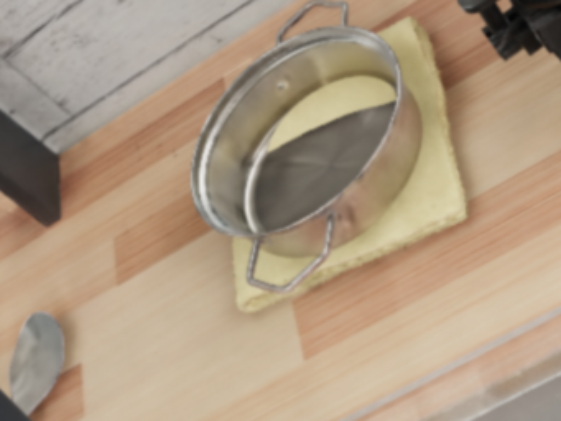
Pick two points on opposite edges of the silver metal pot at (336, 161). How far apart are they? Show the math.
Actual size ≈ 9.8 cm
Edges: (220, 233), (396, 57)
Apparent size = sqrt((396 - 220)^2 + (233 - 57)^2) = 249 px
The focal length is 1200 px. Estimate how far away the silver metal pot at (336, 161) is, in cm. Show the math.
Depth = focal length * actual size / apparent size = 1200 * 9.8 / 249 = 47.2 cm
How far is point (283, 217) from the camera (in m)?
0.495
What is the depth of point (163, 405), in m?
0.491
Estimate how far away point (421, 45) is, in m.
0.508
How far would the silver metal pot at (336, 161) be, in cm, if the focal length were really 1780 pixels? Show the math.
Depth = focal length * actual size / apparent size = 1780 * 9.8 / 249 = 70.1 cm
